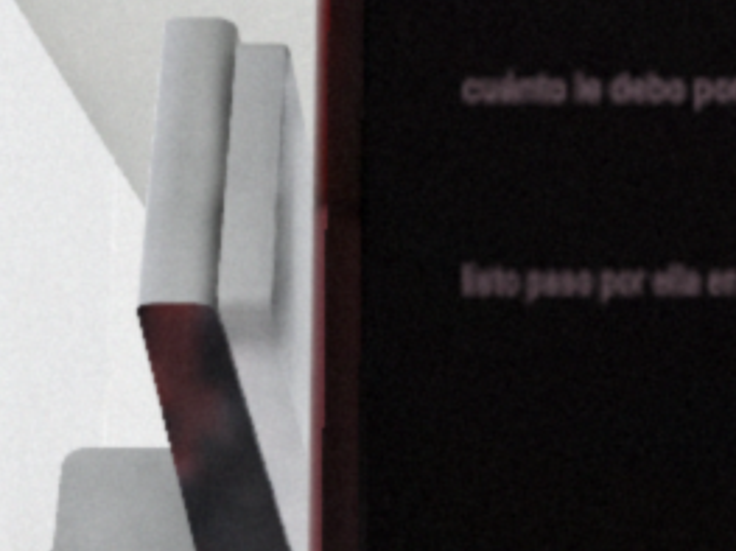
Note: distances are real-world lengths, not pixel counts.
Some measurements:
<question>Calculate the distance from the point at x=9, y=239 to the point at x=362, y=194.</question>
<answer>71.2 centimeters</answer>
<question>Out of the point at x=9, y=239 and the point at x=359, y=51, which one is the farther away?</question>
<answer>the point at x=9, y=239</answer>
<question>In this image, is the point at x=362, y=194 over 9 centimeters away from the camera? Yes or no?</question>
<answer>yes</answer>
<question>Depth of the point at x=96, y=331 from the viewer?</question>
<answer>97.4 centimeters</answer>
<question>Which is more close to camera, the point at x=376, y=172 or the point at x=102, y=60?</question>
<answer>the point at x=376, y=172</answer>
<question>For the log: distance between the point at x=376, y=172 and the point at x=71, y=465?</question>
<answer>9.6 centimeters</answer>
<question>Please estimate how far the point at x=102, y=60 lies from the point at x=96, y=331.</question>
<answer>11.1 centimeters</answer>
<question>Quick one: depth of the point at x=71, y=465?</question>
<answer>21.8 centimeters</answer>
